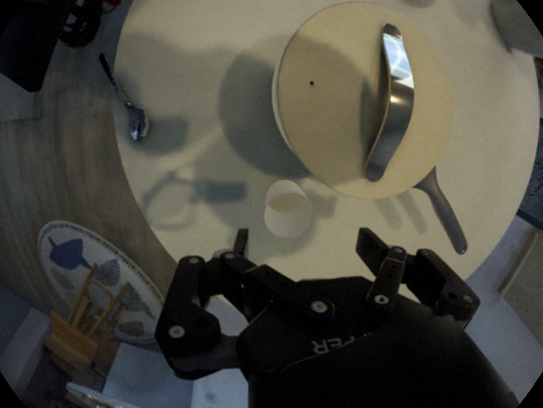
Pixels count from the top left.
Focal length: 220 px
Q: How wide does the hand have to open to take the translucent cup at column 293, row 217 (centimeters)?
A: It measures about 6.8 centimeters.
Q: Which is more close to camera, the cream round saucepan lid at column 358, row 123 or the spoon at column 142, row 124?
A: The cream round saucepan lid is nearer.
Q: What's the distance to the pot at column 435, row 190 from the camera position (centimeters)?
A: I'd say 22.3 centimeters.
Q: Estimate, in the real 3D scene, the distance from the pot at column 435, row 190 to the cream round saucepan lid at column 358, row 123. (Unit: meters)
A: About 0.147 meters.
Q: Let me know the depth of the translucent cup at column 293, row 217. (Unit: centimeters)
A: The translucent cup at column 293, row 217 sits about 33.6 centimeters away.
